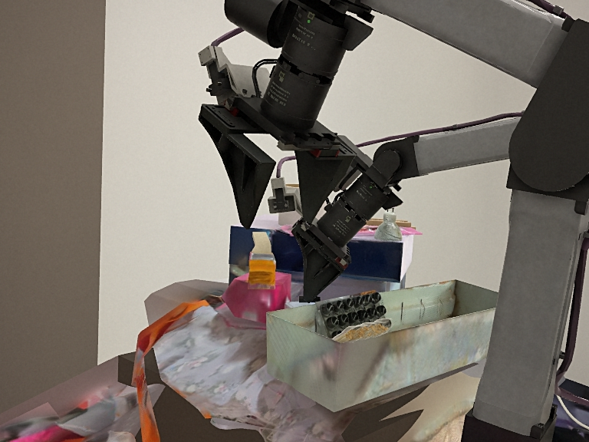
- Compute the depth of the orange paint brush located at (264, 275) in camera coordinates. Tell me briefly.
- From the lens, the orange paint brush located at (264, 275) is about 109.8 centimetres away.
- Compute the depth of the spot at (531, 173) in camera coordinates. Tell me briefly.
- From the lens, the spot at (531, 173) is about 54.5 centimetres away.
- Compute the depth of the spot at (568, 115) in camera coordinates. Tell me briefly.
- From the lens, the spot at (568, 115) is about 52.8 centimetres away.
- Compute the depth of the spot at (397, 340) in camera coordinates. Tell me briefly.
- From the lens, the spot at (397, 340) is about 97.6 centimetres away.
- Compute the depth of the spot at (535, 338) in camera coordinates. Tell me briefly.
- From the lens, the spot at (535, 338) is about 57.4 centimetres away.
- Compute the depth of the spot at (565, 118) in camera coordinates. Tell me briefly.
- From the lens, the spot at (565, 118) is about 52.9 centimetres away.
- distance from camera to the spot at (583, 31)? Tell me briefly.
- Seen from the camera, the spot at (583, 31) lies at a depth of 51.8 centimetres.
